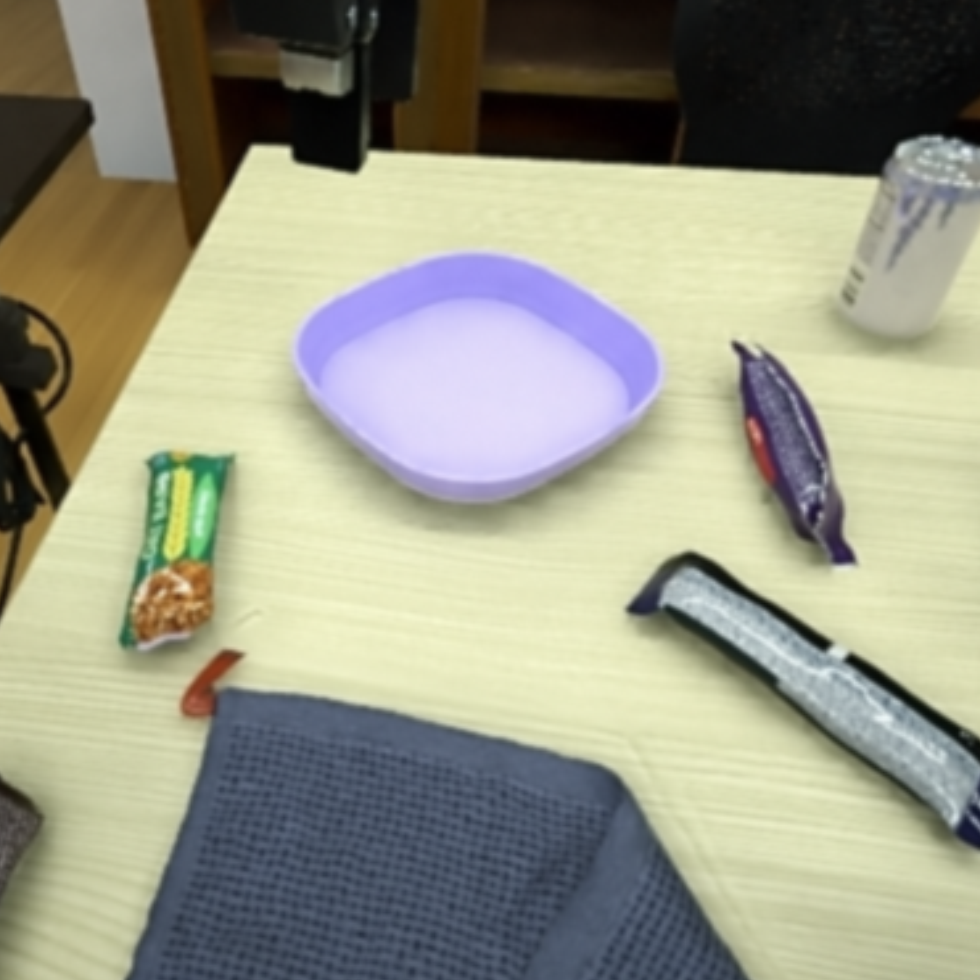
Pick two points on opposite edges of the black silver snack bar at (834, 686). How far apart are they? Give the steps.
True size ≈ 3.4 cm
Edges: (809, 723), (856, 655)
Apparent size = √((856 - 809)² + (723 - 655)²) = 83 px
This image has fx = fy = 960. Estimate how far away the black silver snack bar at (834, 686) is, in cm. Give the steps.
Distance = focal length × true size / apparent size = 960 × 3.4 / 83 = 39.3 cm
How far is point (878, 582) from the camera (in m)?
0.448
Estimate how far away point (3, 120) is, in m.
0.625
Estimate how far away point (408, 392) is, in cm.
54.9
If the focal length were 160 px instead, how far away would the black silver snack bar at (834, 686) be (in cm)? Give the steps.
Distance = focal length × true size / apparent size = 160 × 3.4 / 83 = 6.6 cm
